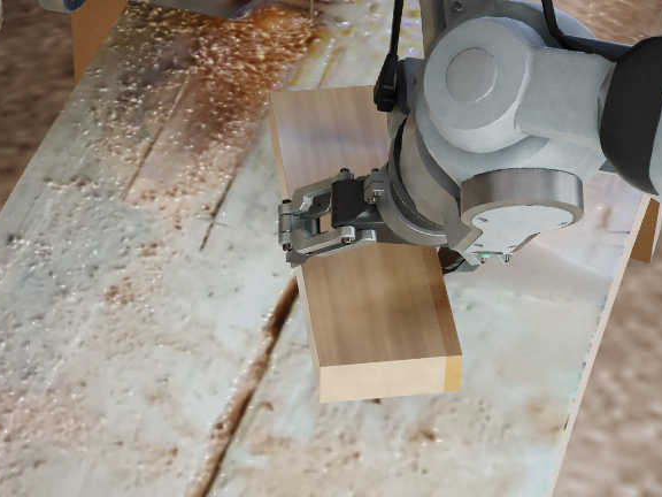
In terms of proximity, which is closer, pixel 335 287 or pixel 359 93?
pixel 335 287

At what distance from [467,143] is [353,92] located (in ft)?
1.364

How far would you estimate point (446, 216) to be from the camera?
1.226 m

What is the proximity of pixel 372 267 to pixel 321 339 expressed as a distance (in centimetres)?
6.6

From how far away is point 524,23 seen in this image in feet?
3.763

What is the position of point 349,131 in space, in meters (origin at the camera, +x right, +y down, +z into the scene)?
(0.012, -0.071, 1.520)

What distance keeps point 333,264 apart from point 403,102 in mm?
141

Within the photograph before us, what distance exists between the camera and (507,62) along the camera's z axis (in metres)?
1.126

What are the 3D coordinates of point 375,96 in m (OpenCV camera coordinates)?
(0.024, -0.082, 1.338)

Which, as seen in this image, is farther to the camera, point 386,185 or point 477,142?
point 386,185

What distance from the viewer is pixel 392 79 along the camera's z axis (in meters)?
1.329

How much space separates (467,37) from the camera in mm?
1140

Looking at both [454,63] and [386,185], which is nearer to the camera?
[454,63]

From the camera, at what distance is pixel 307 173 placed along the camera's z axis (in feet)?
4.894

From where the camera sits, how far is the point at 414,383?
1.393m

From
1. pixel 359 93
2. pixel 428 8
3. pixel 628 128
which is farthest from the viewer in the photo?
pixel 359 93

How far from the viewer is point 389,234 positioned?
1355mm

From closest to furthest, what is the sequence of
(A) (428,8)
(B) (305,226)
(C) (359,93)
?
(A) (428,8)
(B) (305,226)
(C) (359,93)

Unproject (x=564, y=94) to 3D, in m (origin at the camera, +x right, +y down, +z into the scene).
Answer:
(0.105, -0.069, 1.111)

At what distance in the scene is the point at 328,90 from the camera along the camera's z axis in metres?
1.549

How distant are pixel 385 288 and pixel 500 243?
235 mm

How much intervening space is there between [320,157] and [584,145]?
1.314 feet

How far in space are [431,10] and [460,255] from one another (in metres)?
0.207
